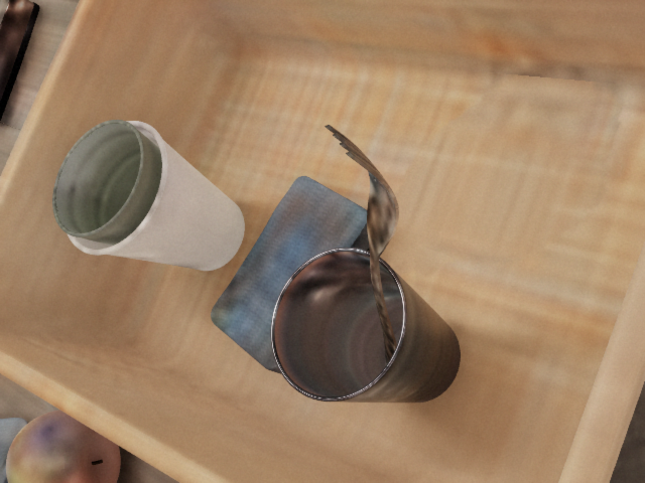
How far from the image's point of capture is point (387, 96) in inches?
20.47

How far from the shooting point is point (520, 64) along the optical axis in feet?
1.510

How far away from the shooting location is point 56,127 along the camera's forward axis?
519mm

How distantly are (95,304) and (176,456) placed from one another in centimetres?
22.9

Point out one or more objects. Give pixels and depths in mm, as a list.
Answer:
- metal utensil (384,220): 341 mm
- white container (200,227): 501 mm

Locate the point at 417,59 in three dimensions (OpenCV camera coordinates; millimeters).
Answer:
(61, -117, 504)

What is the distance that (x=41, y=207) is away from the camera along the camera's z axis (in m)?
0.522

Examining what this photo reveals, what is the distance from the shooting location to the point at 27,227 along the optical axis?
518 mm

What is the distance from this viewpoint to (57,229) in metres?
0.534

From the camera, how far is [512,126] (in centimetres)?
46.5

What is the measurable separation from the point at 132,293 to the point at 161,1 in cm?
21.2

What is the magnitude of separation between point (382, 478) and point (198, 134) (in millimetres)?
299

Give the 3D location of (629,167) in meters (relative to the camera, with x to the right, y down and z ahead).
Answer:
(0.165, -0.040, 0.420)

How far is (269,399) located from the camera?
19.44 inches

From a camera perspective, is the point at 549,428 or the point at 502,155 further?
the point at 502,155

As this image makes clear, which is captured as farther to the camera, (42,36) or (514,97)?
(42,36)

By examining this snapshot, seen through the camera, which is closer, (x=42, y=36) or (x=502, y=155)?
(x=502, y=155)

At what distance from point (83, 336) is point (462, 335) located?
26.9 centimetres
